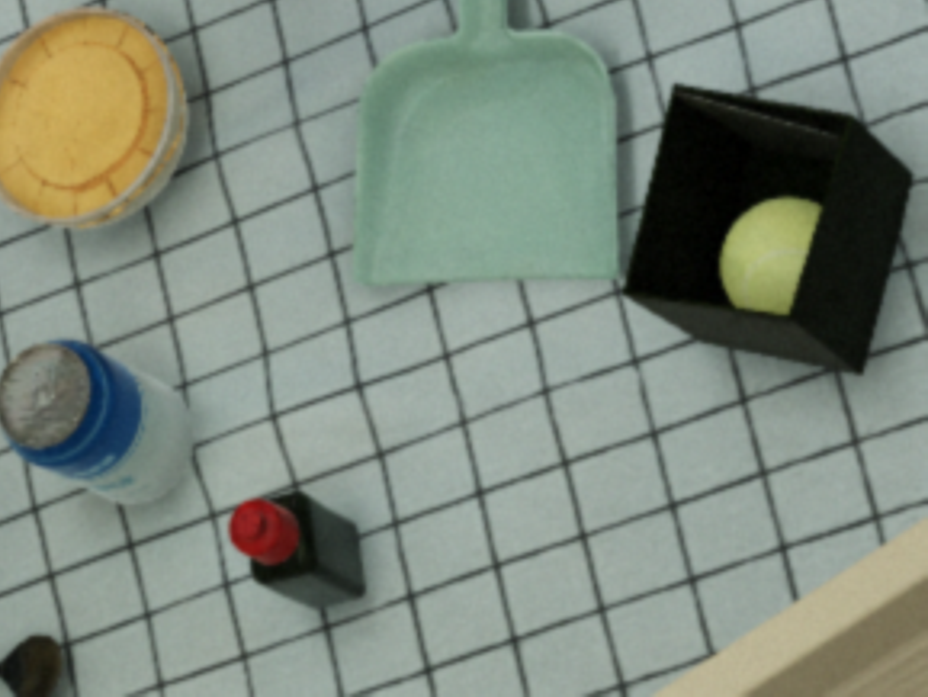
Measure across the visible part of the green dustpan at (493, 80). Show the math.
True size ≈ 12.5 cm
Edge pixels: (363, 83), (609, 78)
Size in the image = sqrt((609 - 363)^2 + (83 - 78)^2) = 246 px
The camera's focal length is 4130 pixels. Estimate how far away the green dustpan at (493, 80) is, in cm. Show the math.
Distance = focal length * true size / size in the image = 4130 * 12.5 / 246 = 209.9 cm
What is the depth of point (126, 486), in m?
2.068
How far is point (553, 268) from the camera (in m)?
2.031
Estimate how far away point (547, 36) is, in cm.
204.4
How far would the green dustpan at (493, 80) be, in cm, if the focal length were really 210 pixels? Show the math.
Distance = focal length * true size / size in the image = 210 * 12.5 / 246 = 10.7 cm
